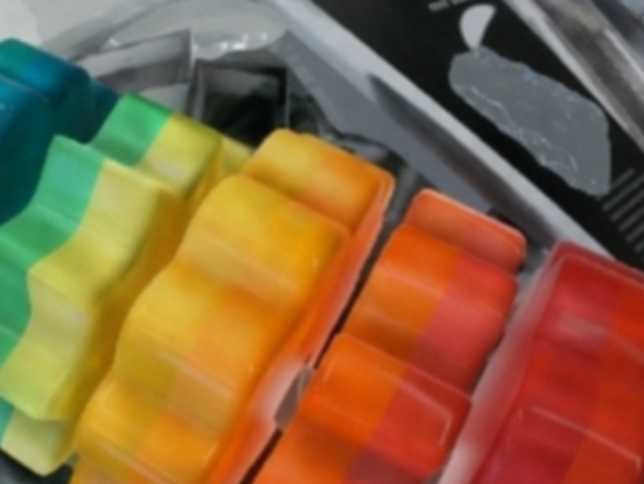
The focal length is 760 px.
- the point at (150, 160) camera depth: 18.7 cm.
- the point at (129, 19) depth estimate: 33.3 cm.
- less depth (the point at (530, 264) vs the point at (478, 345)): The point at (478, 345).
